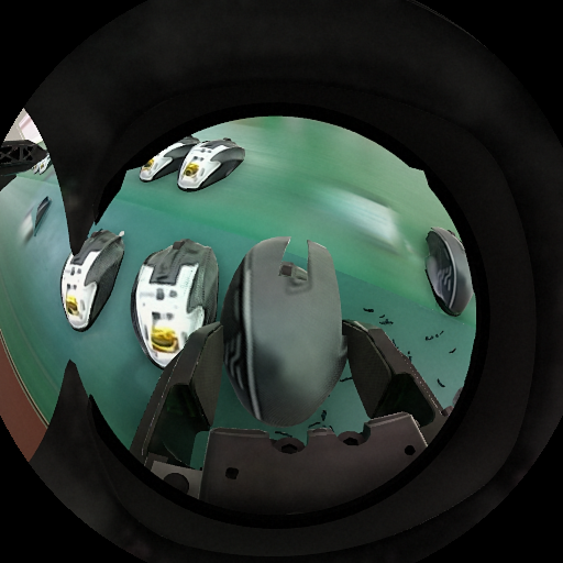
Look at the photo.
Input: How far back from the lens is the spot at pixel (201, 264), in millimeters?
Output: Approximately 164 millimeters.
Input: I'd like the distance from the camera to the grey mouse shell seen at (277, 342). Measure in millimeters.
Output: Approximately 88 millimeters.
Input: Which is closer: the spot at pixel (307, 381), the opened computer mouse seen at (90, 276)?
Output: The spot at pixel (307, 381).
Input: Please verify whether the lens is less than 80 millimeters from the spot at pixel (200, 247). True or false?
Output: False.
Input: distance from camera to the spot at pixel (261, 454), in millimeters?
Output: Approximately 23 millimeters.
